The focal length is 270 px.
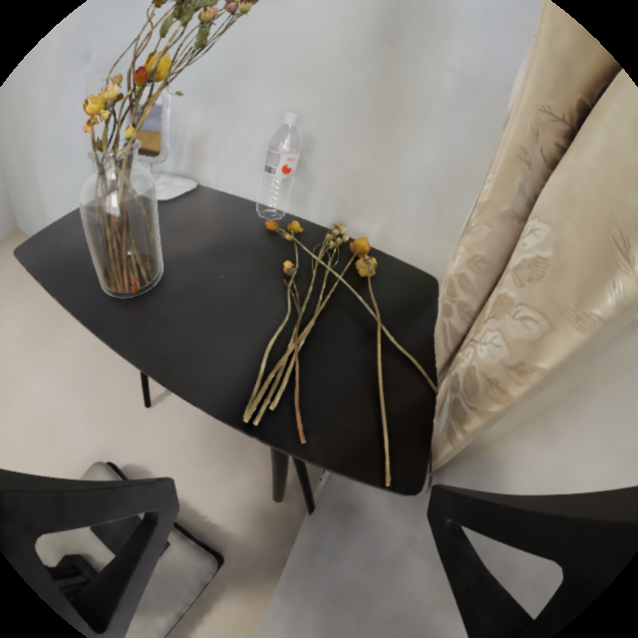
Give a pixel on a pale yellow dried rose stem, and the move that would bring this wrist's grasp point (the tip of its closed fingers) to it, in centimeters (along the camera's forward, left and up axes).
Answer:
(366, 269), offset (38.1, -8.8, 14.7)

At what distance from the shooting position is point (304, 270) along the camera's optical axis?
441 millimetres

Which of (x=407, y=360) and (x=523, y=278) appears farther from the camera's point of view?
(x=407, y=360)

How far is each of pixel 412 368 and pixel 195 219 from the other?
0.47 m

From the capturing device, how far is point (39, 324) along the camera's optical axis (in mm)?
872

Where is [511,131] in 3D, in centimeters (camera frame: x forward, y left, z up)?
(14.2, -15.6, 15.2)

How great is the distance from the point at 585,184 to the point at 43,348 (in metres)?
1.65

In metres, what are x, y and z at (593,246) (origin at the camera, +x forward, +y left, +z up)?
(0.084, -0.139, 0.037)

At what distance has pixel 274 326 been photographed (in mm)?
346

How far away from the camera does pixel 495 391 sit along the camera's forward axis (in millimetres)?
155

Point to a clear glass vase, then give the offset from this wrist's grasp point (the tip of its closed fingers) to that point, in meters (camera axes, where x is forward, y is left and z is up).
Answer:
(116, 214), offset (0.145, 0.211, 0.175)

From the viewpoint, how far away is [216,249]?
1.383 ft

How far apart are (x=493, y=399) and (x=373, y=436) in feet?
0.50

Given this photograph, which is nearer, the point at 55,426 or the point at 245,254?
the point at 245,254

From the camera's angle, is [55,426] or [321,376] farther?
[55,426]

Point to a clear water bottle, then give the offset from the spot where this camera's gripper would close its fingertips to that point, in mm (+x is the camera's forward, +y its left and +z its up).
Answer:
(280, 141), offset (331, 61, 377)

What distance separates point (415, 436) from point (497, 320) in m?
0.19

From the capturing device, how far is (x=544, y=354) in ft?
0.39

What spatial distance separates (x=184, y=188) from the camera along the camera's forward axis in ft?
1.77

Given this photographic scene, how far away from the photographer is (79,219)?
388 mm

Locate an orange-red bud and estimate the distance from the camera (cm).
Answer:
(139,80), 14.8 cm
